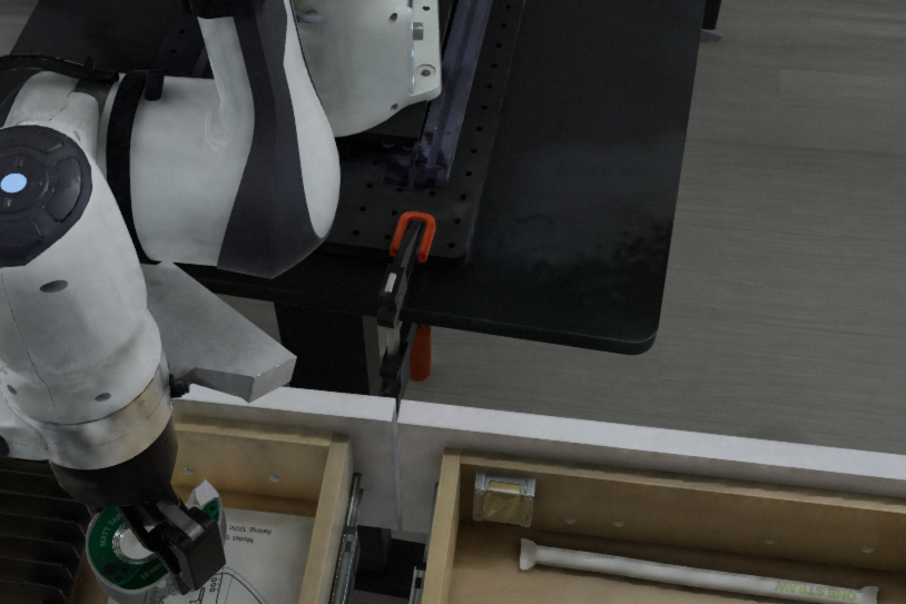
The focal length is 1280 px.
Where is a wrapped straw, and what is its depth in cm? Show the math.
Pixel: (679, 576)
Endpoints: (521, 553), (877, 602)
Span in the image = sqrt((877 - 521)^2 + (602 - 553)^2) = 359 px
Actual span: about 24.1 cm
Distance from the camera = focal length * actual span / span in the image = 1280 * 24.1 / 359 = 85.9 cm
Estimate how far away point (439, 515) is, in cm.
83.1
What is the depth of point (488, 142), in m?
1.040
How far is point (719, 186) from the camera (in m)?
2.002
